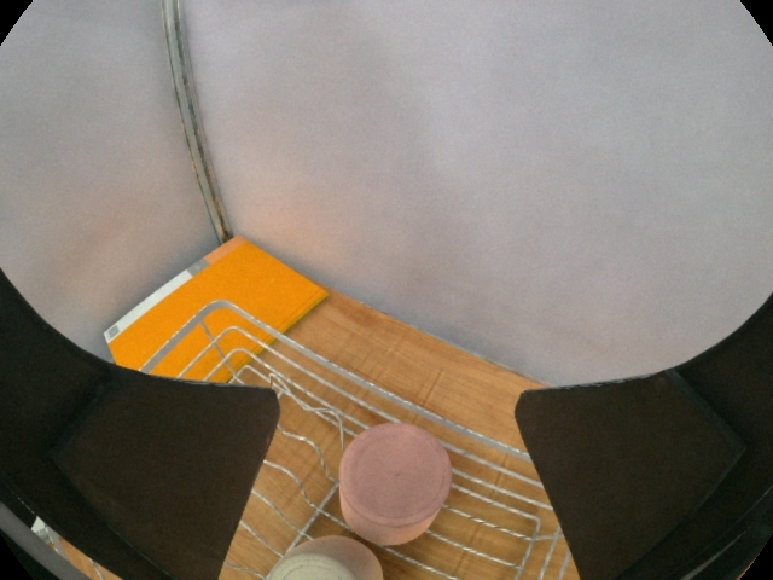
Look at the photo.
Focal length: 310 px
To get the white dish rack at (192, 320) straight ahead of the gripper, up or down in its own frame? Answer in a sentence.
For pointing at the white dish rack at (192, 320), the required vertical shift in the gripper's frame is down.
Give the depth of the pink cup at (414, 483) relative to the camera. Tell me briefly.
143 millimeters, roughly.
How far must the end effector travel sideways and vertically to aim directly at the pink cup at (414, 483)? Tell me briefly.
Roughly 11 millimeters to the right and 80 millimeters down.
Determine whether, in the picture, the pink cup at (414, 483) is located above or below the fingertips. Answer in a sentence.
The pink cup at (414, 483) appears below the fingertips in the picture.
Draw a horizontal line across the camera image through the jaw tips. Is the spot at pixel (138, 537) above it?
No.
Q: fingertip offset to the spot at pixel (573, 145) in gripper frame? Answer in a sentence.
The fingertips need to go 143 millimeters to the right, 96 millimeters up and 151 millimeters forward.
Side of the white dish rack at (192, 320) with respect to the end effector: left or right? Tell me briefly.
Left, judging by the image.
